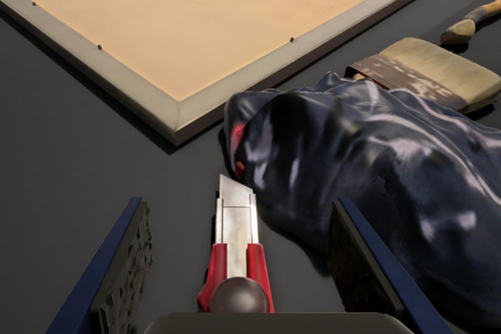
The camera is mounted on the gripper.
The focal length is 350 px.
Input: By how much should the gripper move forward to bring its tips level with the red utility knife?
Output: Something like 18 mm.
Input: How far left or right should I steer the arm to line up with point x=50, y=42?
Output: Best guess: 148 mm left.
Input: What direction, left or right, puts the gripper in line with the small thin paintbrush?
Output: I'm going with right.
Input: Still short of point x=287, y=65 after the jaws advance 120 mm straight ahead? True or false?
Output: true
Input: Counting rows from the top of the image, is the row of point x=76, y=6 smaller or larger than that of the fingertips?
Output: The row number is smaller for point x=76, y=6.
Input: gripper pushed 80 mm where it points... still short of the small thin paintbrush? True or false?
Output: true
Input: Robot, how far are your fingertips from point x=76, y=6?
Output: I estimate 297 mm.
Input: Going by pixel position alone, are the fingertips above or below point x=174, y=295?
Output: The fingertips appear above point x=174, y=295 in the image.
